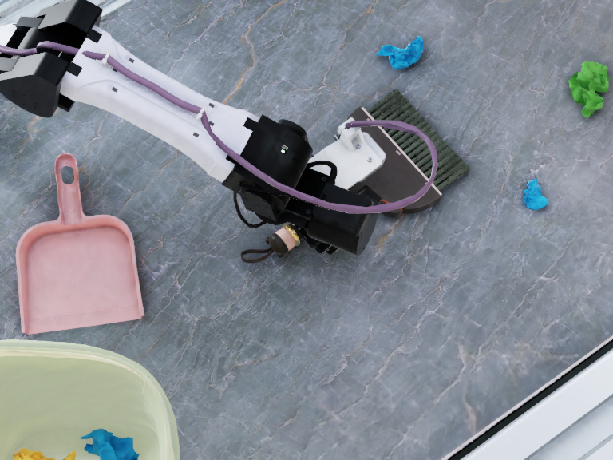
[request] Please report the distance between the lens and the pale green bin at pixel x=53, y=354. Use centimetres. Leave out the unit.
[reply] 95
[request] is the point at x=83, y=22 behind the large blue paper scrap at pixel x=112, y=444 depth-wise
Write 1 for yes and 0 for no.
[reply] 0
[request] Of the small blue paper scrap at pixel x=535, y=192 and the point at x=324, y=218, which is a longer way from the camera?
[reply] small blue paper scrap at pixel x=535, y=192
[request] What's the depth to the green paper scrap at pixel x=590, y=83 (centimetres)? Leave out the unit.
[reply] 134
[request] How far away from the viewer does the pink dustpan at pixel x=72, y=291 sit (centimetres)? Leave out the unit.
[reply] 127
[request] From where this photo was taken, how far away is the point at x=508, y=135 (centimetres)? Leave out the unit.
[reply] 135
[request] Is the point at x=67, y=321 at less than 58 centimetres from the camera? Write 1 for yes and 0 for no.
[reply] 0
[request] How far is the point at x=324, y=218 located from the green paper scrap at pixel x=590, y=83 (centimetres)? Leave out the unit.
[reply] 46
